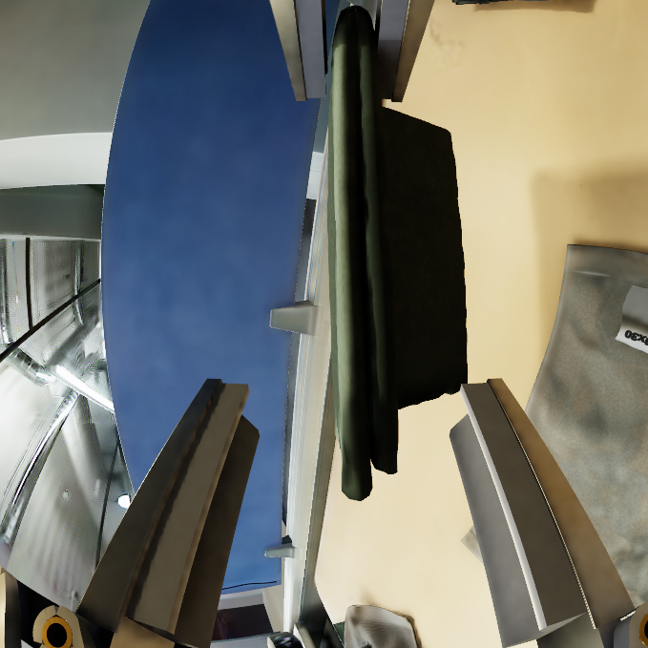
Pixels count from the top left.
Input: Gripper frame: pixel <475, 46>'s up/down offset from the tool axis? Answer in millimeters. Reply in plain English.
Output: Offset is 206 millimeters up.
Input: Where's the folded dark green towel near <417, 267> relative to you, gripper frame, all three ways? Answer in millimeters. Reply in plain English.
Output: About 32 millimeters to the right, 9 millimeters up and 89 millimeters forward.
Input: Where's pixel <561, 219> relative to you, gripper frame, all three ways? Answer in millimeters. Reply in plain English.
Output: 158 millimeters to the right, 31 millimeters up and 156 millimeters forward.
Input: In this image, how far are the gripper's fingertips from pixel <596, 140>? Answer in millimeters. Reply in plain English.
Output: Something like 250 millimeters.
Input: Does reaching pixel <475, 46> mean moving the hand left or right? Reply in plain English.
Output: My answer: right.
Input: From the camera, how far is pixel <475, 46>? Answer in millimeters. Reply in plain English.
Output: 267 millimeters.
